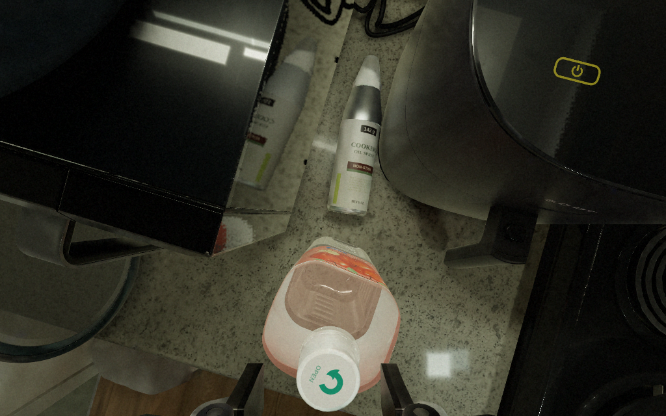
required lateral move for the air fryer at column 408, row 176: right
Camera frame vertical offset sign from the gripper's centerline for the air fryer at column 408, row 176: up
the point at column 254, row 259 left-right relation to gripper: left
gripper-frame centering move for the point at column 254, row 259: left: 106 mm; up: 20 mm
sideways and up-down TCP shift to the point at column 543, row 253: right: 308 mm; up: 29 mm
